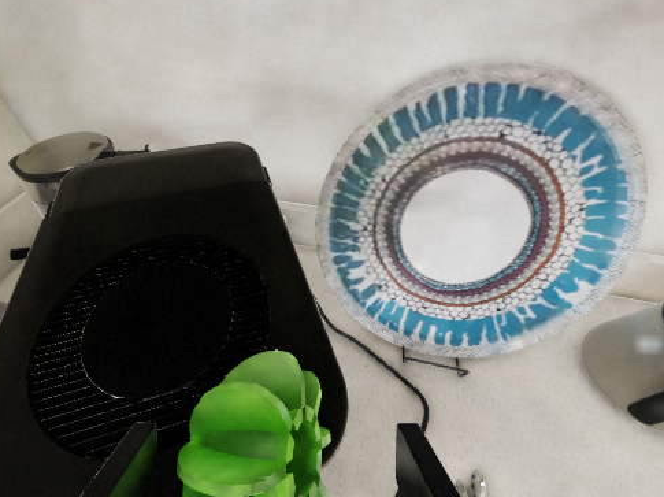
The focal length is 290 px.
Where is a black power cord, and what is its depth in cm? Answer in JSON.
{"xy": [423, 400], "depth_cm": 41.7}
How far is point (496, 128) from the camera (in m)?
0.383
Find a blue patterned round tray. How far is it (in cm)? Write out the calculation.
Position in the image: (512, 240)
Endpoints: (379, 106), (586, 313)
Apparent size = √((586 - 379)² + (313 - 106)²) = 293 px
True size ≈ 42.1 cm
Depth = focal length · true size / apparent size = 290 · 42.1 / 293 = 41.7 cm
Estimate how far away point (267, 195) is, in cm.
23.4
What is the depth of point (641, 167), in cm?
36.3
